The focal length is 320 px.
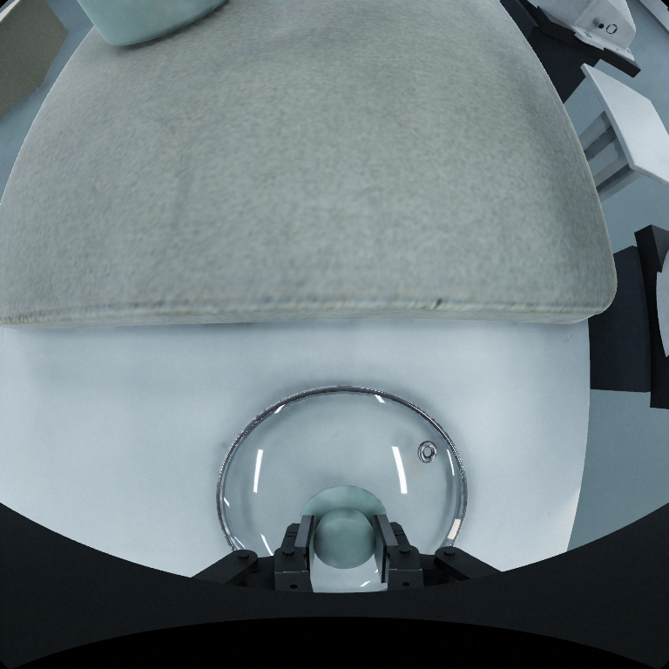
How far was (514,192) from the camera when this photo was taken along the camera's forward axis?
0.528 ft

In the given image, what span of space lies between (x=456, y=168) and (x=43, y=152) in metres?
0.336

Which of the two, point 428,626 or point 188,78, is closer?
point 428,626

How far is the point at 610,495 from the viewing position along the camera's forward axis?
0.912 metres

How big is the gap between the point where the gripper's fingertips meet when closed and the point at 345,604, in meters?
0.163

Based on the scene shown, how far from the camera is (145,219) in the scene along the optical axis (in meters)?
0.160

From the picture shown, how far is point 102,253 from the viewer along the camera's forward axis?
0.520ft

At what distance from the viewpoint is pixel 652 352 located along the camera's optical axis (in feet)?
0.644

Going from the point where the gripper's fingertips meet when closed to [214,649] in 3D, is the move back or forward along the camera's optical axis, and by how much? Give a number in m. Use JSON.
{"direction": "back", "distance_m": 0.134}

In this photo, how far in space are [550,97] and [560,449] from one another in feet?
0.926

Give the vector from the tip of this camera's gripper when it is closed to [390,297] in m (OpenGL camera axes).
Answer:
(0.023, 0.124, -0.010)

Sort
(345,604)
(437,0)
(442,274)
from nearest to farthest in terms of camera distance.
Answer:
1. (345,604)
2. (442,274)
3. (437,0)

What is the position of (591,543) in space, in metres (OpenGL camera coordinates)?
(0.017, -0.014, -0.013)

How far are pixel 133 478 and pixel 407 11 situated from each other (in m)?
0.452

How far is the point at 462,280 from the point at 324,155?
0.337ft

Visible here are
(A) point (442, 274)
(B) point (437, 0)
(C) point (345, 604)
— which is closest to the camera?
(C) point (345, 604)

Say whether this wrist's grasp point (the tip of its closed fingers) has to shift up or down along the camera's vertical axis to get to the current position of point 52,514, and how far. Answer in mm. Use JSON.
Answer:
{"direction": "down", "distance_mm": 62}

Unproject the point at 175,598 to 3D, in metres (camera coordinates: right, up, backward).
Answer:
(-0.008, -0.014, -0.011)

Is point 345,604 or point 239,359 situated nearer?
point 345,604

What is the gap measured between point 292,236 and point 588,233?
19.0 centimetres

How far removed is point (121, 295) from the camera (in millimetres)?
157

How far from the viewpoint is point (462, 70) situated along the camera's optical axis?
0.172 metres

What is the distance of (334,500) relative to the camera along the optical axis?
157 mm

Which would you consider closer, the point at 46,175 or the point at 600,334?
the point at 46,175

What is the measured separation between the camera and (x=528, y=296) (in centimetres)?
15.6

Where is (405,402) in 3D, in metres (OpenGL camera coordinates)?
(0.041, -0.040, -0.180)

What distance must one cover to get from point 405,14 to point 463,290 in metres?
0.263
